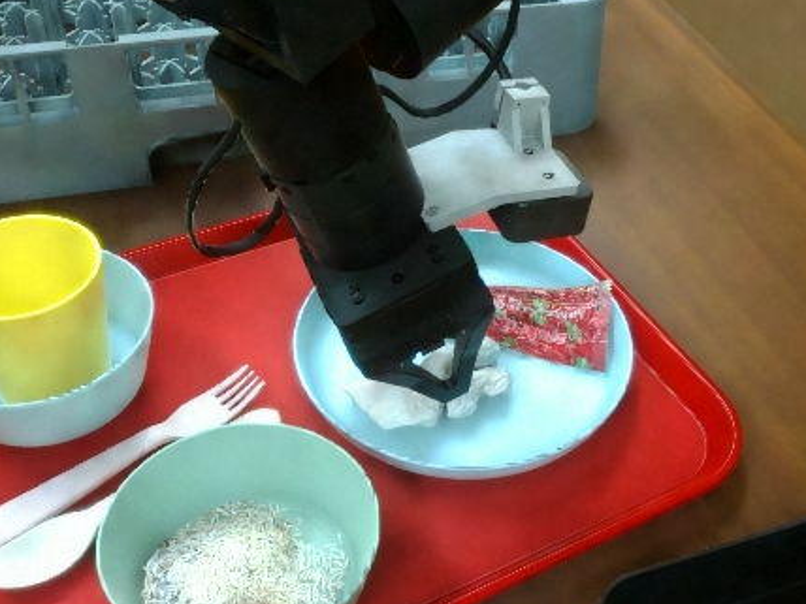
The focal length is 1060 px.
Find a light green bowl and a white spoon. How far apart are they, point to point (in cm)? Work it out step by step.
Light green bowl: at (225, 471), depth ≈ 50.7 cm
White spoon: at (61, 546), depth ≈ 49.6 cm
Offset across the image ≈ 8.1 cm
Depth offset = 50.7 - 49.6 = 1.1 cm
Distance = √(offset across the image² + depth offset²) = √(8.1² + 1.1²) = 8.2 cm
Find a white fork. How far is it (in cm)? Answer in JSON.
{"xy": [102, 467], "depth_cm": 52.5}
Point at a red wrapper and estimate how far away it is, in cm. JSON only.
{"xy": [537, 315], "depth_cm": 60.8}
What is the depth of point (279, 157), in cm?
41.0
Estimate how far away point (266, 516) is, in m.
0.512
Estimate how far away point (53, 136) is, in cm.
66.8
